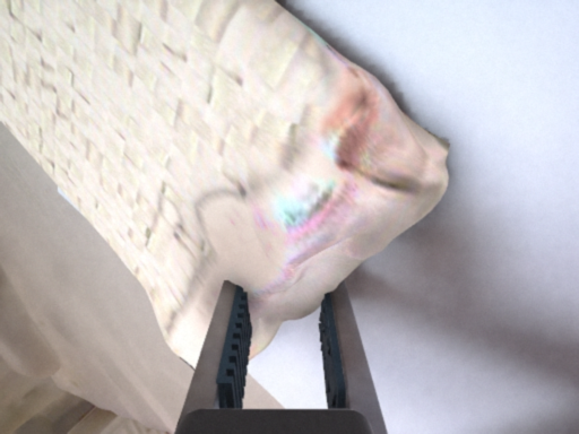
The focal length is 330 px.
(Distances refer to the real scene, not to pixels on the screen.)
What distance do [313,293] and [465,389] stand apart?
0.08 meters

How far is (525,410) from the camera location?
0.12 m

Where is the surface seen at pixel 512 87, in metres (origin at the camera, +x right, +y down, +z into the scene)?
(0.056, -0.033, 0.084)

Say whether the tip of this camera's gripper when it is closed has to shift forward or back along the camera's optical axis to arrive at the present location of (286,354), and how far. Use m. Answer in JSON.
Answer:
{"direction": "forward", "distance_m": 0.057}

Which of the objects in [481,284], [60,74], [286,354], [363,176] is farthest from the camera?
[286,354]

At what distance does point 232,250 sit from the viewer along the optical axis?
114mm

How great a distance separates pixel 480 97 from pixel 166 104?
0.306ft

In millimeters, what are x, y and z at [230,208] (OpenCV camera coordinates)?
(-20, -3, 111)

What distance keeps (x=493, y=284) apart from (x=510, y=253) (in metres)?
0.01

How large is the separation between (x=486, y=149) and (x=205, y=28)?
8.5 centimetres

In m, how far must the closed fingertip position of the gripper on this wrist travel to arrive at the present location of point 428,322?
0.05

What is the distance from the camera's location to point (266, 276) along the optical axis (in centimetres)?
10.5

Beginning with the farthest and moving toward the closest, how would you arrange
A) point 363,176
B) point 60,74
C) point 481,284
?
point 60,74 → point 481,284 → point 363,176

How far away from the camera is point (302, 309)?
0.369 ft

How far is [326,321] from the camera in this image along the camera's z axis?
0.341 ft

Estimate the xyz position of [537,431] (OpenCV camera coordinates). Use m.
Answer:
(0.089, 0.077, 0.120)

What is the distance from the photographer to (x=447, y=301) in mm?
118

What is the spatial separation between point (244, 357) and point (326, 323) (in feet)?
0.09

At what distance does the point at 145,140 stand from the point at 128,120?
0.01m

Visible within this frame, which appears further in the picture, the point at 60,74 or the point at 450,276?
the point at 60,74

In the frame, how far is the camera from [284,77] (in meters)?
0.09

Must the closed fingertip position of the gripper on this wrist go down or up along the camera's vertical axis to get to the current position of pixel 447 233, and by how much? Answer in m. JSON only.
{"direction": "up", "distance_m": 0.028}

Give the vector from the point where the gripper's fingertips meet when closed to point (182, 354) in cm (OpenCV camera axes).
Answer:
(-4.8, 3.1, 3.1)

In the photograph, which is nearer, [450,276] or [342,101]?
[342,101]

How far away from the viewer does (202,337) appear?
14.1 centimetres

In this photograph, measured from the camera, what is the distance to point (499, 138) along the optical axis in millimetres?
90

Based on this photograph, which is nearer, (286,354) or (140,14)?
(140,14)
